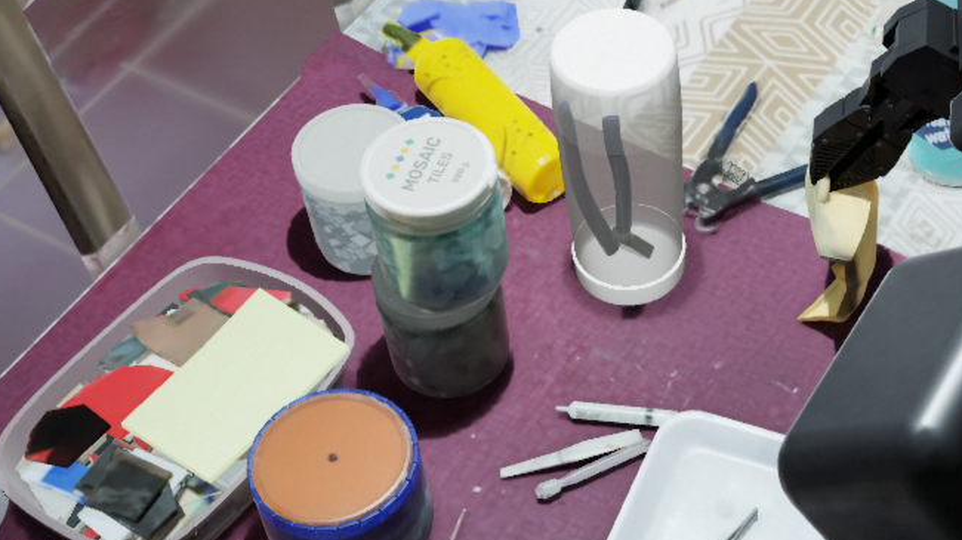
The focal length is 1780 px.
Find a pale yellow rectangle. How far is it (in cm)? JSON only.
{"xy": [221, 394], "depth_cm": 137.8}
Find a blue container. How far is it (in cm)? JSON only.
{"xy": [317, 454], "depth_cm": 131.8}
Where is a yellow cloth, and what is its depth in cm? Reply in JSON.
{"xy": [851, 234], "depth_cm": 140.5}
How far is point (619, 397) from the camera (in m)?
1.468
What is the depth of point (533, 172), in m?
1.561
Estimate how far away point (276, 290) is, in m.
1.466
